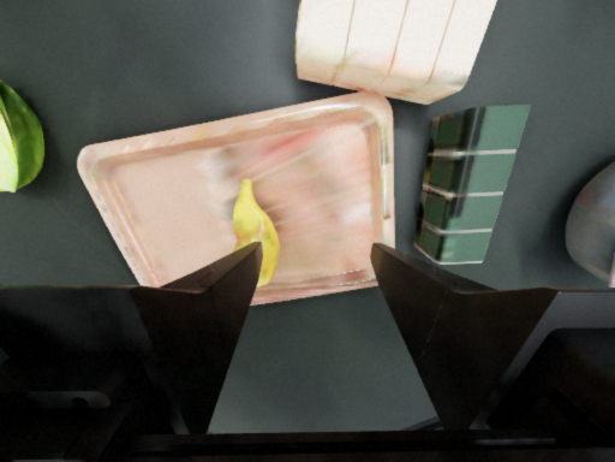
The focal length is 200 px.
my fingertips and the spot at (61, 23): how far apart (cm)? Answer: around 20.5 cm
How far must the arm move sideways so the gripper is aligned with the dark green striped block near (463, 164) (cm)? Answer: right: 8.7 cm
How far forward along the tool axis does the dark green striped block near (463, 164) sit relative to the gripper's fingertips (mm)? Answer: around 24 mm
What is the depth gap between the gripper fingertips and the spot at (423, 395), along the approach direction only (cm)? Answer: around 4.6 cm
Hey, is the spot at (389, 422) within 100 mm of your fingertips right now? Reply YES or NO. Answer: NO
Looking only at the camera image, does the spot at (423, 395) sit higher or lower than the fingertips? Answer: lower
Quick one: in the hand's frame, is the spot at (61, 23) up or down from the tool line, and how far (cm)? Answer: up: 12.1 cm
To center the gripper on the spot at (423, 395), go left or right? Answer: right
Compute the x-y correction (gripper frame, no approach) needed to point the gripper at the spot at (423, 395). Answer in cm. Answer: right: 14.1 cm, down: 23.3 cm
